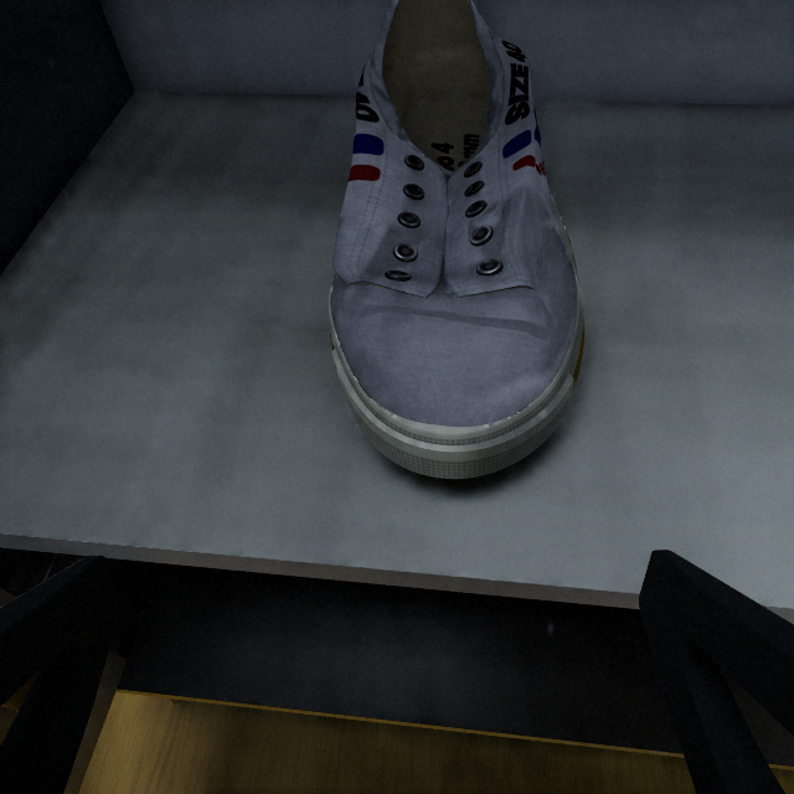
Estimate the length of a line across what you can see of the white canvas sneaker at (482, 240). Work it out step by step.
Real size ≈ 9.0 cm
Opposite edges: (336, 240), (569, 240)
Apparent size = 569 - 336 = 233 px
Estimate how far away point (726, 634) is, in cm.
8.4
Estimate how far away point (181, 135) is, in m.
0.342
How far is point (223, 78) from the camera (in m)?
0.364
